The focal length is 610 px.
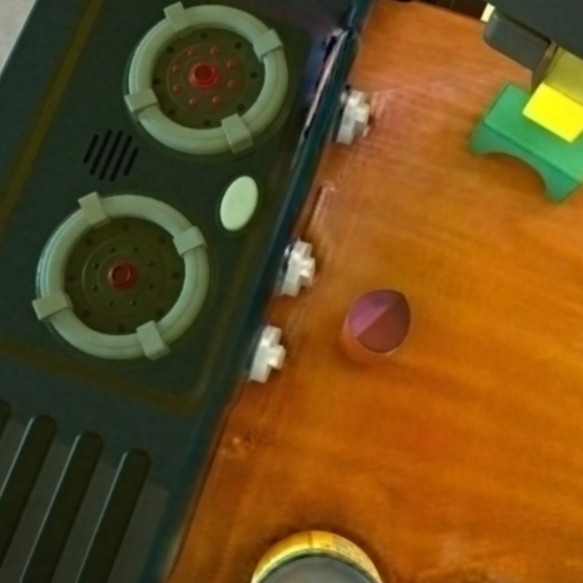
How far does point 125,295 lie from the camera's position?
0.297 m

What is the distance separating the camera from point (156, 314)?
29.7 centimetres

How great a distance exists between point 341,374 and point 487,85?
19.2 cm

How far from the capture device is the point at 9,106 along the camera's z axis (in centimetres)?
32.2

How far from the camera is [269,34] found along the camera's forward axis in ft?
1.043

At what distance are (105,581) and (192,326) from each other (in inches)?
4.67

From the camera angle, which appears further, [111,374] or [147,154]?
[147,154]

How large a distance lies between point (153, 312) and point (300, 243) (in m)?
0.083

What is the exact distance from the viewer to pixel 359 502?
0.316m

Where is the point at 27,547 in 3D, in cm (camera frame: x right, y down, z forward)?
(-11.8, 11.5, 27.6)

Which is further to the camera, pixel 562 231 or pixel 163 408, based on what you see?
pixel 562 231

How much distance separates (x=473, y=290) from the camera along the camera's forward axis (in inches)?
13.31

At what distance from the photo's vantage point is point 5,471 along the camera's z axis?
283 millimetres

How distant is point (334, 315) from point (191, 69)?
0.495ft

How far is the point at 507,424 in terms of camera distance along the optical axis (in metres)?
0.322

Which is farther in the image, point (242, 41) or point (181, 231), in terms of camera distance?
point (242, 41)

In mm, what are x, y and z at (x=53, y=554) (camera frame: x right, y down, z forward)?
(-105, 116, 273)
